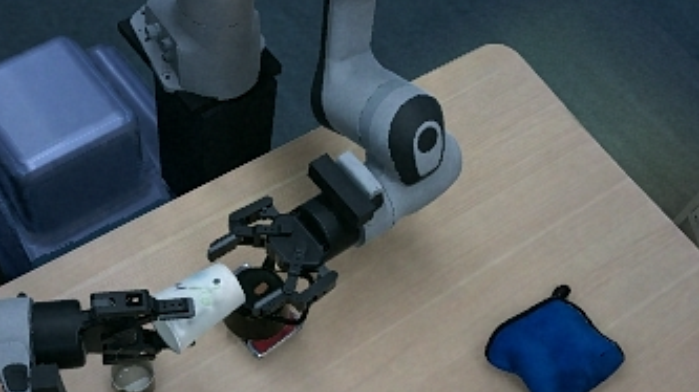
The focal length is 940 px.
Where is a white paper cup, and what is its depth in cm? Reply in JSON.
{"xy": [206, 294], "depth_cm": 102.7}
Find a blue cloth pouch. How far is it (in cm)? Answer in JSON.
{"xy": [559, 349], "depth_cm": 133.9}
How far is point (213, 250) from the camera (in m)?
1.075
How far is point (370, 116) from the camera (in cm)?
108.5
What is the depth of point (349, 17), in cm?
107.6
